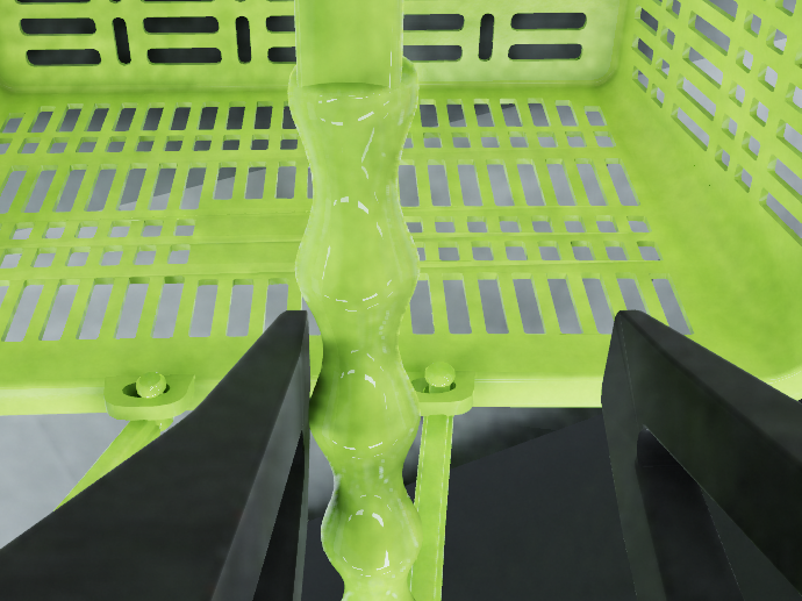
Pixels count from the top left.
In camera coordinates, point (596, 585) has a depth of 41 cm.
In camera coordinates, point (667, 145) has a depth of 37 cm.
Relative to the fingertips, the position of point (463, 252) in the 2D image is higher.
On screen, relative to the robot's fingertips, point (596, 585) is lower.
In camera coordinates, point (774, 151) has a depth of 30 cm.
